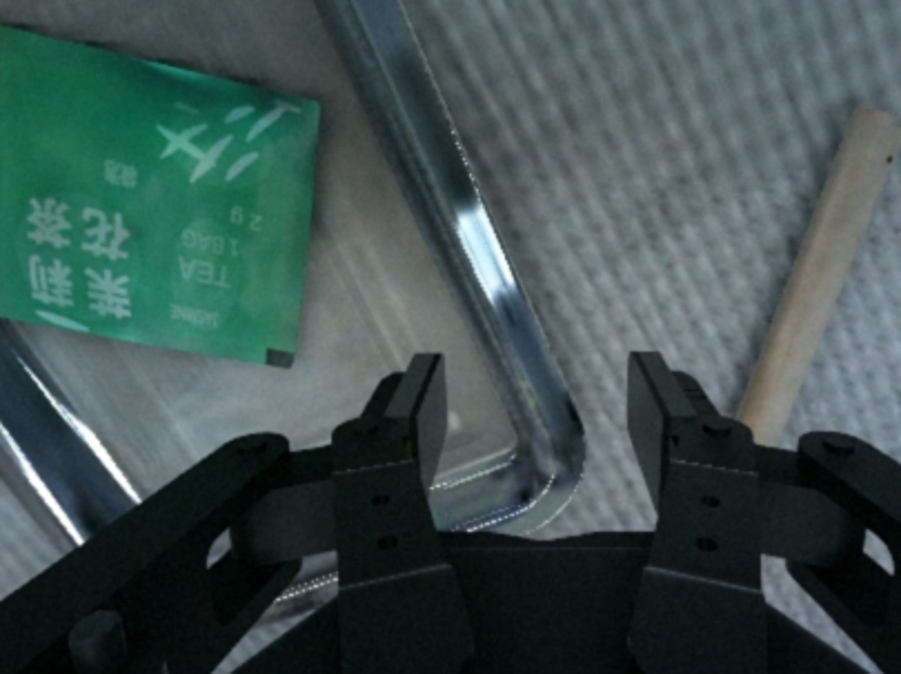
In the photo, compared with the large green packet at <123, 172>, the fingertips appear lower.
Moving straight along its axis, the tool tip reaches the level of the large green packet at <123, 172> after 4.8 centimeters.
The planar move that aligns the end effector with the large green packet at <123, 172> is 12.4 centimeters left and 4.9 centimeters up.
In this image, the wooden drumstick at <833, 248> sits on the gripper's right.
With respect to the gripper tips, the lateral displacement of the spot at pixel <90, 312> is 14.7 centimeters left.
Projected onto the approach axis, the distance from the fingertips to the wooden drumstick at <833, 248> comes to 5.1 centimeters.
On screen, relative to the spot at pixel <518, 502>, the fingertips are higher.
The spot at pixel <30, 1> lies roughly 18.3 centimeters from the fingertips.
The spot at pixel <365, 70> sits 10.4 centimeters from the gripper's fingertips.
